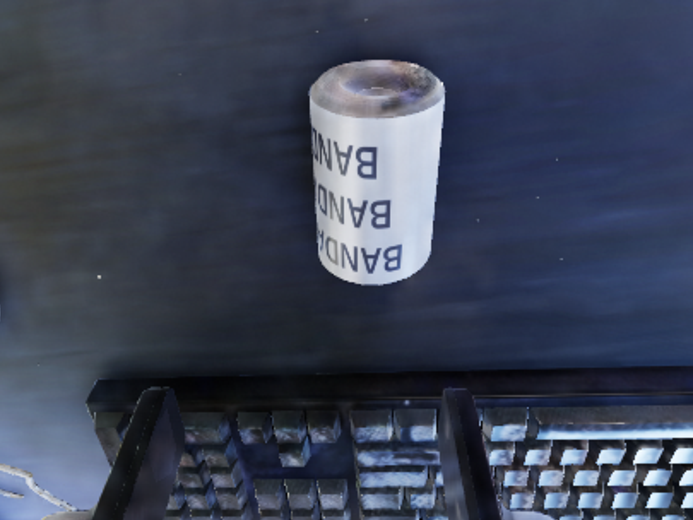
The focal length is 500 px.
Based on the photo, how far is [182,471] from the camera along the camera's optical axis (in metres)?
0.306

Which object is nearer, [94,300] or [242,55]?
[242,55]

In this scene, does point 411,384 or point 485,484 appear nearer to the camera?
point 485,484

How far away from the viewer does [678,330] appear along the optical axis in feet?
0.873

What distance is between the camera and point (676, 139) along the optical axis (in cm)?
20.1

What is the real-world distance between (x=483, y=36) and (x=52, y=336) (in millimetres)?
269

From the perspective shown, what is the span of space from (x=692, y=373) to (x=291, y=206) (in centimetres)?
23.1

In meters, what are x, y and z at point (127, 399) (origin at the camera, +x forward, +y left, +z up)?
(0.290, 0.122, -0.076)

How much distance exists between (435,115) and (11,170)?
0.187 meters

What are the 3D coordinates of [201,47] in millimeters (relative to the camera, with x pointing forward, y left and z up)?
(184, 55, 81)

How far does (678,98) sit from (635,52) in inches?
1.10

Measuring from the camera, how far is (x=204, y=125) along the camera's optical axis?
0.204m

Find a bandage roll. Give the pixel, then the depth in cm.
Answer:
(379, 190), 16.9 cm

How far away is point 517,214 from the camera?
0.226m

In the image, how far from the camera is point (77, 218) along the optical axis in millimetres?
235

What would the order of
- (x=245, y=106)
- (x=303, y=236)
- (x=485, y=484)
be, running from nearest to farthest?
(x=485, y=484), (x=245, y=106), (x=303, y=236)

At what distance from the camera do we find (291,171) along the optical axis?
216 millimetres

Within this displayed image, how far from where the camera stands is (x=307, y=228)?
234mm
